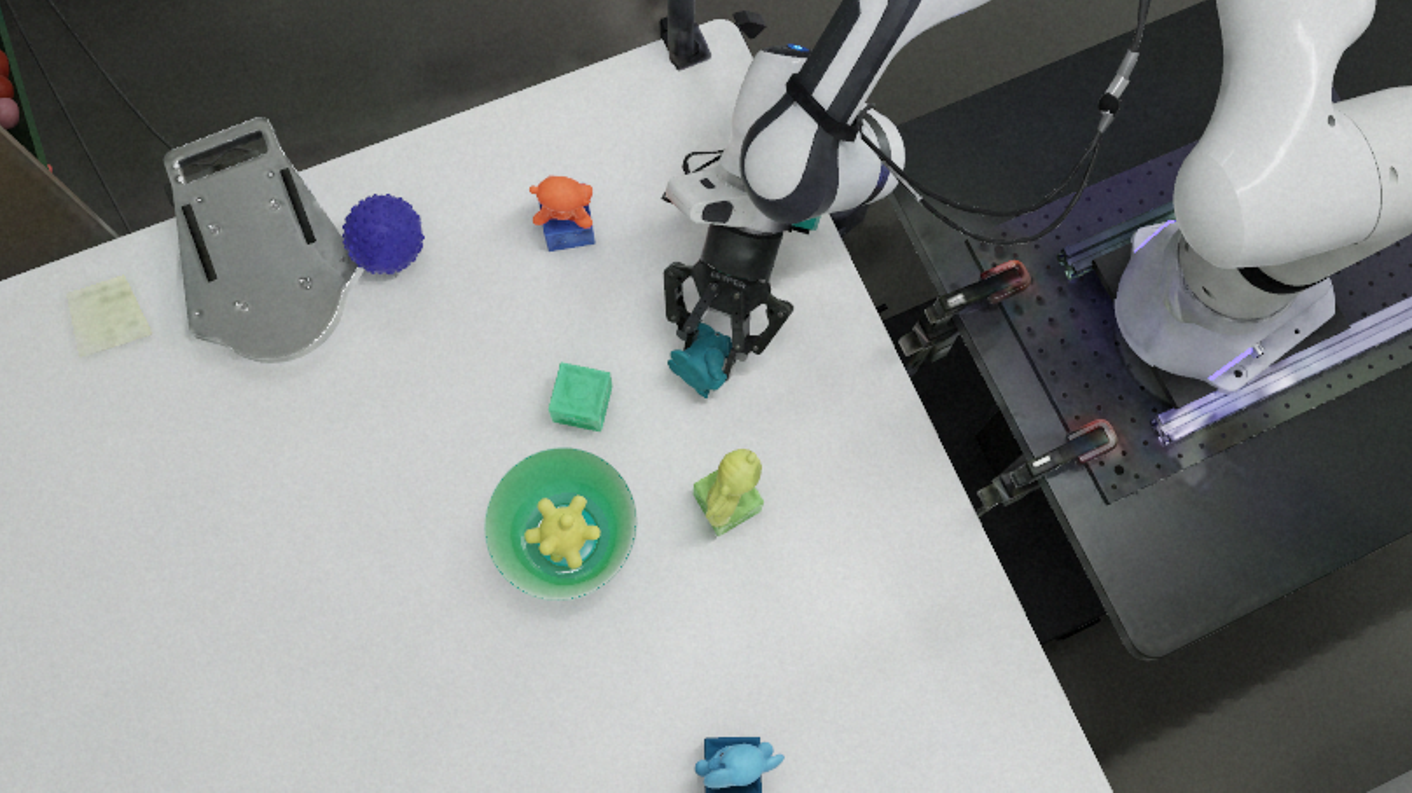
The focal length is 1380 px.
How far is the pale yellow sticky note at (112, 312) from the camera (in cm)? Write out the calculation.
Physical span ≈ 7.2 cm
Edges: (73, 325), (139, 304)
Apparent span = sqrt((139 - 73)^2 + (325 - 304)^2) = 69 px
Depth = focal length * physical span / apparent span = 1380 * 7.2 / 69 = 144.0 cm
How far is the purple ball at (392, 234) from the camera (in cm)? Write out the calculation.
Physical span ≈ 8.3 cm
Edges: (342, 234), (422, 234)
Apparent span = 422 - 342 = 80 px
Depth = focal length * physical span / apparent span = 1380 * 8.3 / 80 = 143.2 cm
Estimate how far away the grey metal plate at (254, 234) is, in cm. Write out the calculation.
Physical span ≈ 16.8 cm
Edges: (183, 286), (319, 203)
Apparent span = sqrt((319 - 183)^2 + (286 - 203)^2) = 159 px
Depth = focal length * physical span / apparent span = 1380 * 16.8 / 159 = 145.8 cm
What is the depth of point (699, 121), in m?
1.593
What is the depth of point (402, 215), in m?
1.463
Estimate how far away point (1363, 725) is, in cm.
212.1
